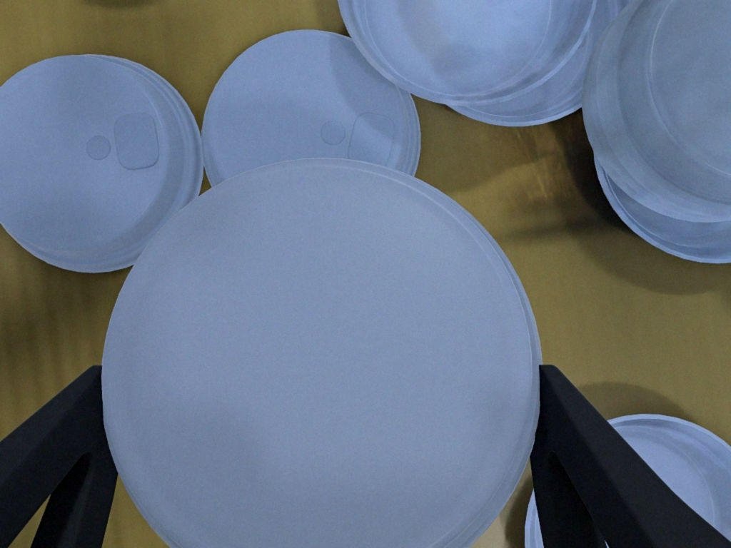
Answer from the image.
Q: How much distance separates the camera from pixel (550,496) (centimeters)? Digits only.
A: 9.2
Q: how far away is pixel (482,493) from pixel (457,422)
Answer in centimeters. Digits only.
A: 1.1
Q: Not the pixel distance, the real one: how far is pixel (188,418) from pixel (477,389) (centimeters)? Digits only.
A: 4.6
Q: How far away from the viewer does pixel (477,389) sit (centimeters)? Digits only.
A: 8.6
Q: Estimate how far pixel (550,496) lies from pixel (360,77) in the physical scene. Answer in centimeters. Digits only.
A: 14.9
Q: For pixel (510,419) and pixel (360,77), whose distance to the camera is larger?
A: pixel (360,77)
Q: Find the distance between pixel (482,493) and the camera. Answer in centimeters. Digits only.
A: 8.2
